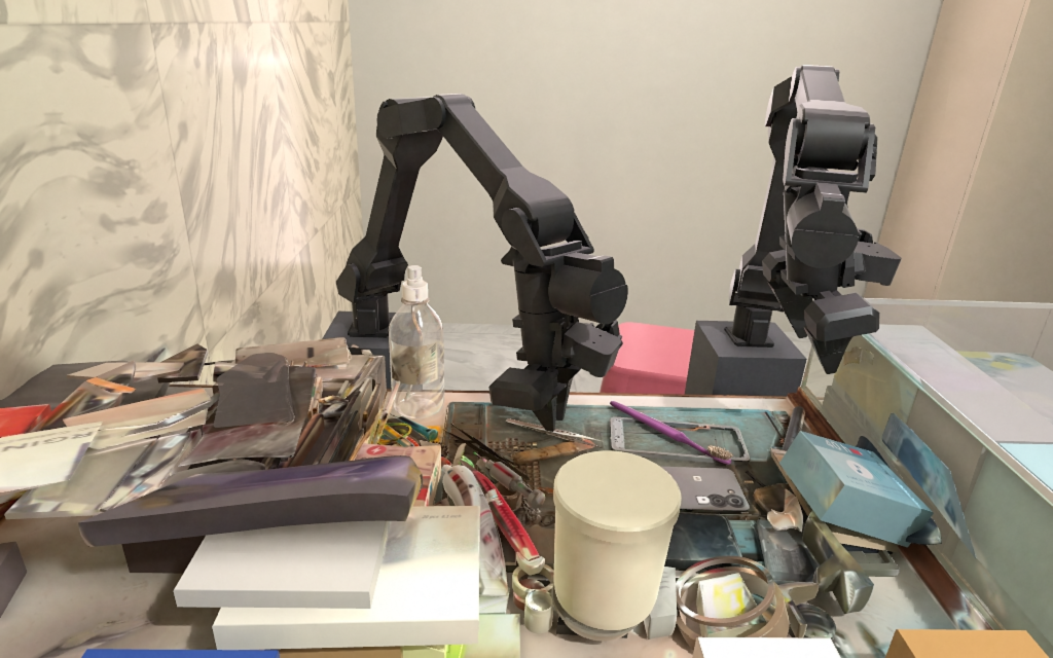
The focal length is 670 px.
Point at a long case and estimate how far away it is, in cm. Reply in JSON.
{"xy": [315, 502], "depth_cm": 53.1}
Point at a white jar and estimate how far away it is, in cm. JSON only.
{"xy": [628, 526], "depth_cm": 47.8}
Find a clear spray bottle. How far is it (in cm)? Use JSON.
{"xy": [416, 345], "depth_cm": 80.3}
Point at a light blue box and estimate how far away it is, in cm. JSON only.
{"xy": [846, 479], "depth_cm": 62.5}
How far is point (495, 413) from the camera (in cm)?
86.7
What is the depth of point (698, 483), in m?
0.738
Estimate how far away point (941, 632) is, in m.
0.451
